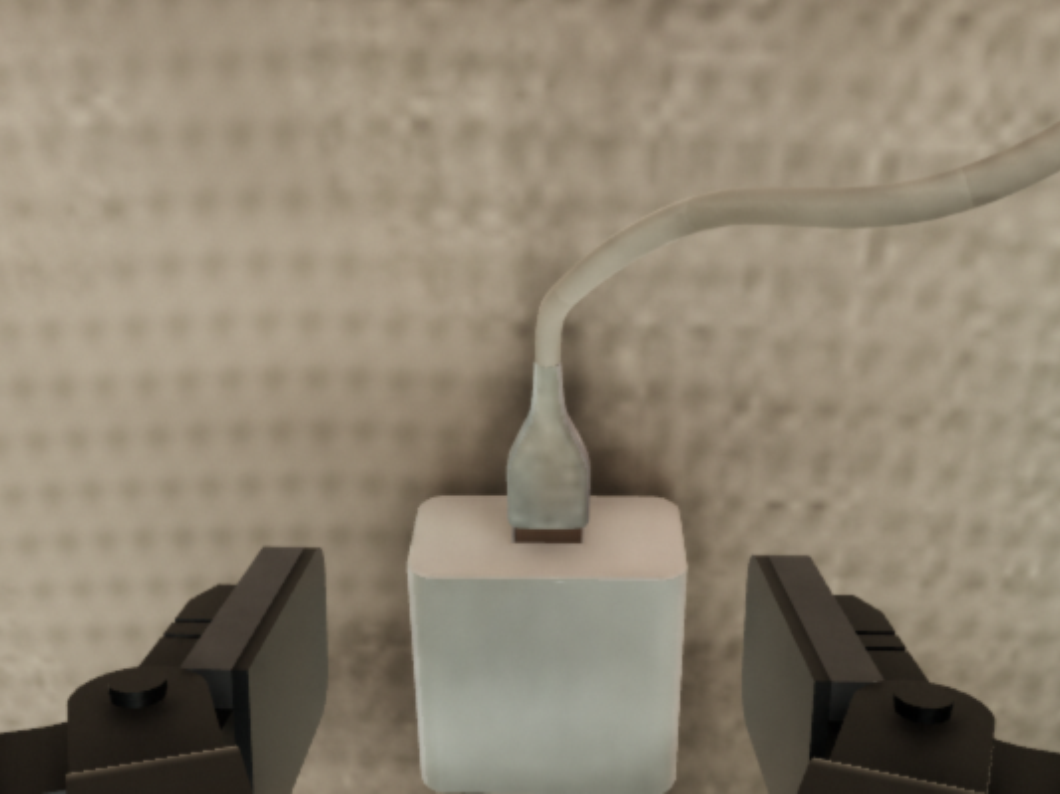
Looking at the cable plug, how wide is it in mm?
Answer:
14
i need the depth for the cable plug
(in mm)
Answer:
221
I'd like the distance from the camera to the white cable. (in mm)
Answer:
121
